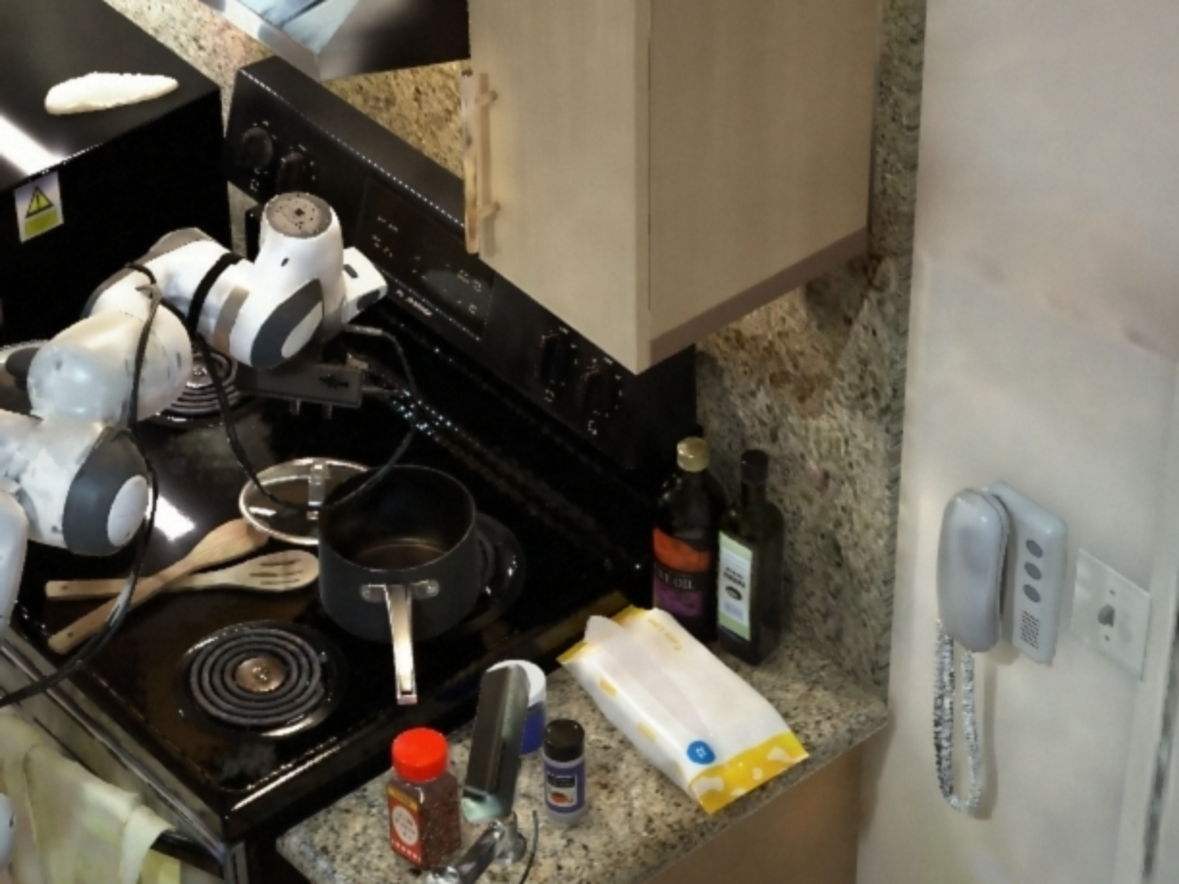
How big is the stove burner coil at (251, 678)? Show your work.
Actual span ≈ 14.8 cm
Edges: (193, 692), (326, 661)
Apparent span = √((326 - 193)² + (692 - 661)²) = 137 px
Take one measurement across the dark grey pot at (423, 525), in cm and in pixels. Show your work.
Actual span ≈ 17.1 cm
Edges: (320, 588), (480, 581)
Apparent span = √((480 - 320)² + (588 - 581)²) = 160 px
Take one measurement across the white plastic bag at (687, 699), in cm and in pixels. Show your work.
Actual span ≈ 13.6 cm
Edges: (640, 753), (721, 662)
Apparent span = √((721 - 640)² + (753 - 662)²) = 122 px
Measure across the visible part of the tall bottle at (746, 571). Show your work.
Actual span ≈ 7.1 cm
Edges: (717, 571), (783, 573)
Apparent span = √((783 - 717)² + (573 - 571)²) = 66 px
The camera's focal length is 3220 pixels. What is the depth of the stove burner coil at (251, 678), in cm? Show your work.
Distance = focal length × actual span / apparent span = 3220 × 14.8 / 137 = 347.9 cm
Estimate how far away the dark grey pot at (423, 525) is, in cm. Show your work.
Distance = focal length × actual span / apparent span = 3220 × 17.1 / 160 = 344.1 cm
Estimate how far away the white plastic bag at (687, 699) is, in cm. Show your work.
Distance = focal length × actual span / apparent span = 3220 × 13.6 / 122 = 359.0 cm
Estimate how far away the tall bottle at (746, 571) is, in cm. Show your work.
Distance = focal length × actual span / apparent span = 3220 × 7.1 / 66 = 346.4 cm
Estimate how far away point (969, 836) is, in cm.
351.7
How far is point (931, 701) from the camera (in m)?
3.460
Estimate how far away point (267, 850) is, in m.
3.346
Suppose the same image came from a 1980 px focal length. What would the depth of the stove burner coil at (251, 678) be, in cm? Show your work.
Distance = focal length × actual span / apparent span = 1980 × 14.8 / 137 = 213.9 cm
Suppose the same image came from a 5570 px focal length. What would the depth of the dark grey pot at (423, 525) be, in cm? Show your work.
Distance = focal length × actual span / apparent span = 5570 × 17.1 / 160 = 595.3 cm
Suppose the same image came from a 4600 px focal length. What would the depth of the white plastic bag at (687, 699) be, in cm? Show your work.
Distance = focal length × actual span / apparent span = 4600 × 13.6 / 122 = 512.8 cm
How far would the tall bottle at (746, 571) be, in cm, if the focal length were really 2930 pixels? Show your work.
Distance = focal length × actual span / apparent span = 2930 × 7.1 / 66 = 315.2 cm
